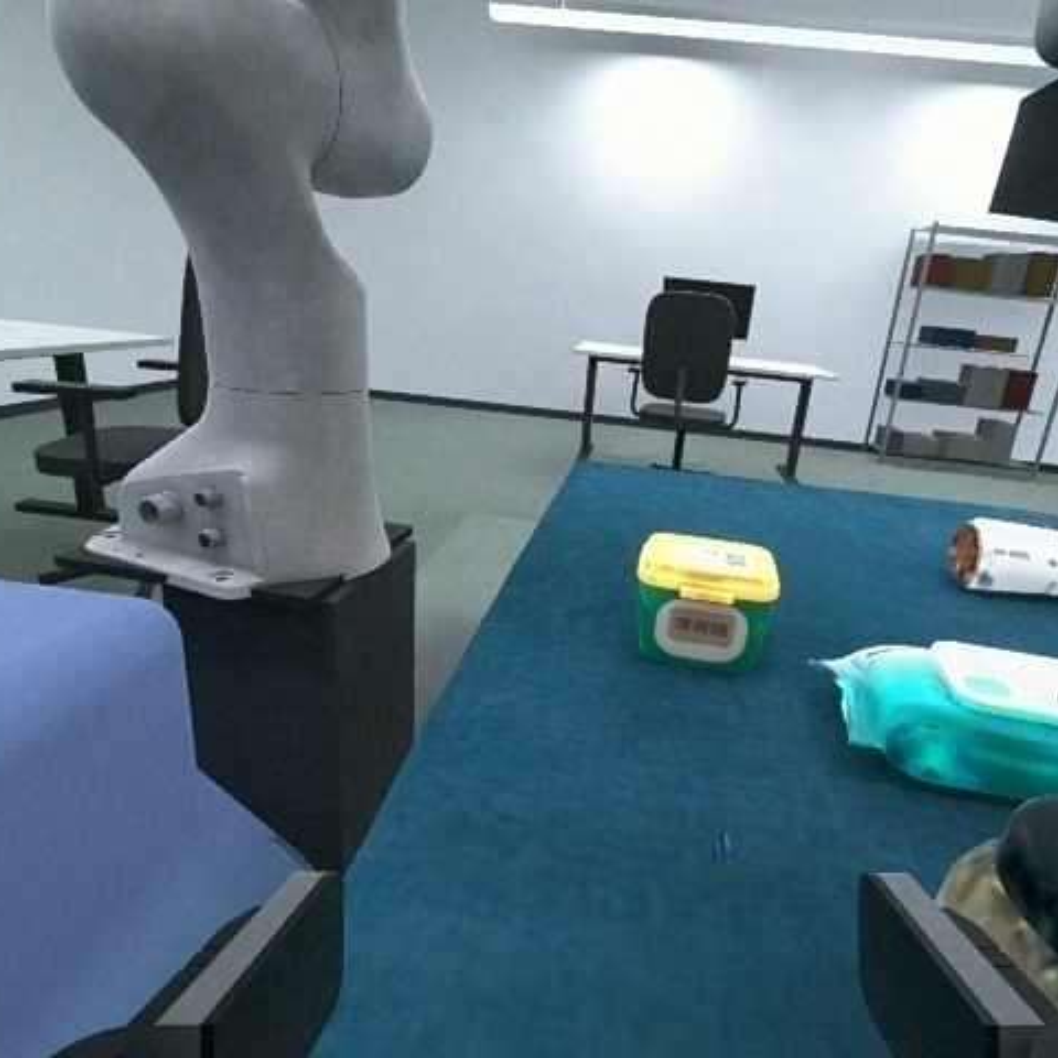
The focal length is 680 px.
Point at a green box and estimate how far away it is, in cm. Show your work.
Pixel: (697, 600)
Opposite edges: (639, 593), (771, 612)
Span in pixels = √((771 − 639)² + (612 − 593)²) = 133 px
Actual span ≈ 8.3 cm
Distance from the camera = focal length × actual span / span in pixels = 680 × 8.3 / 133 = 42.4 cm
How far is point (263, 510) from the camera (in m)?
0.477
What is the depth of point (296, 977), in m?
0.095
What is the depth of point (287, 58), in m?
0.399
